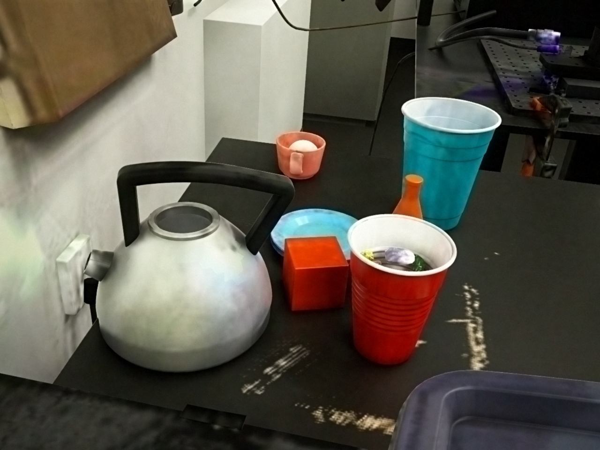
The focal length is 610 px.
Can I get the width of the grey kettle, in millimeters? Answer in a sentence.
That'd be about 122 mm.
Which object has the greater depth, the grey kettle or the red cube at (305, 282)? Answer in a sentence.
The red cube is the farther one.
